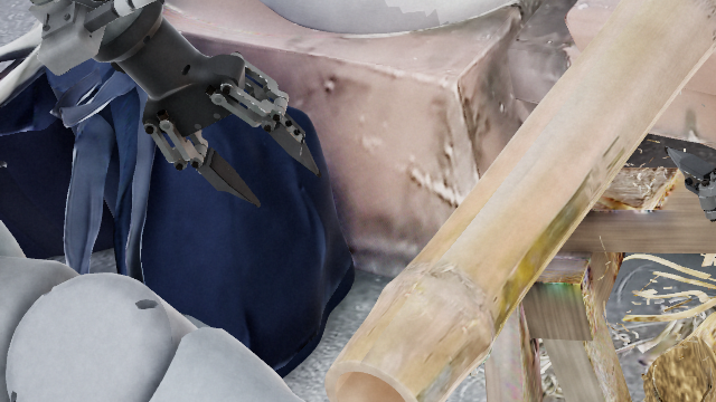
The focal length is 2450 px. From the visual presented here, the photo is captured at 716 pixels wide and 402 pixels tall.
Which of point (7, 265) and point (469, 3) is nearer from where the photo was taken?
point (7, 265)

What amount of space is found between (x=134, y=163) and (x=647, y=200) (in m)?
0.675

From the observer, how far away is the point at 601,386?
2103mm

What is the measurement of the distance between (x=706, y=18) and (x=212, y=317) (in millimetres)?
713

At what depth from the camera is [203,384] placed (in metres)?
1.294

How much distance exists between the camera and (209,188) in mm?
2338

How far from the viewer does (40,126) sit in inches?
99.04

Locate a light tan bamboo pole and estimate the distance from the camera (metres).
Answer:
(462, 284), 1.695 metres

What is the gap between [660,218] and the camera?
6.018 ft

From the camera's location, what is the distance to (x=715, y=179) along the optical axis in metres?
1.514

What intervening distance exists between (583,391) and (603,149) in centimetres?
35.9

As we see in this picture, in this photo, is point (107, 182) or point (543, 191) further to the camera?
point (107, 182)

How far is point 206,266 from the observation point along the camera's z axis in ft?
7.866

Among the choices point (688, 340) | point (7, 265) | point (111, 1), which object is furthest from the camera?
point (688, 340)

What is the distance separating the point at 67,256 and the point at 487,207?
782 millimetres

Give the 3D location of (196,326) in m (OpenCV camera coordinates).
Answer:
(-0.092, 0.072, 1.390)

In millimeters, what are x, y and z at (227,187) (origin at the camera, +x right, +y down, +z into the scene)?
(-100, -11, 1878)

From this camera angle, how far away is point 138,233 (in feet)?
7.716
